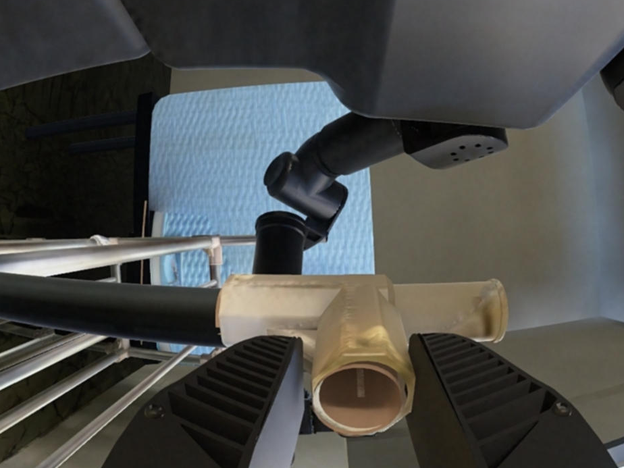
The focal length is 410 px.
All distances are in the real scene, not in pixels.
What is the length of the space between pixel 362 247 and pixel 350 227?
0.169ft

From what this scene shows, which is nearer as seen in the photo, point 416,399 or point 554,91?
point 416,399

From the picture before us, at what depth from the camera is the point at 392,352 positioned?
0.093 m

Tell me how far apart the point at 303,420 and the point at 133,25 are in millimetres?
426

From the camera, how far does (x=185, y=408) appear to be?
0.233 feet

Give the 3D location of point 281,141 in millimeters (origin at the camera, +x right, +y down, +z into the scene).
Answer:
(-72, -212, 922)

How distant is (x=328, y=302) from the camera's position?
127 millimetres

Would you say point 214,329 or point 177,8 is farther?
point 177,8

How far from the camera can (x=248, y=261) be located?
3.016 ft

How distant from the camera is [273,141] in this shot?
0.923 metres

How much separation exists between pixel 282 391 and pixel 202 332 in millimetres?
60

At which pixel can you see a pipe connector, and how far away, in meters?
[366,328], 0.102 meters

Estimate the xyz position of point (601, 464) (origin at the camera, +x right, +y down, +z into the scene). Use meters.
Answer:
(0.043, 0.036, 0.044)

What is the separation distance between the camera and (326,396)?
107 millimetres

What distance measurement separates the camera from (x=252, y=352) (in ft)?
0.290

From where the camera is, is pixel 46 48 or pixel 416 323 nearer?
pixel 416 323

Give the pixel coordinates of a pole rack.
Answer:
[126,308]

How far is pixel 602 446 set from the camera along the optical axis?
0.156 feet

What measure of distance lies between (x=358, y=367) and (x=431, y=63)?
0.234m
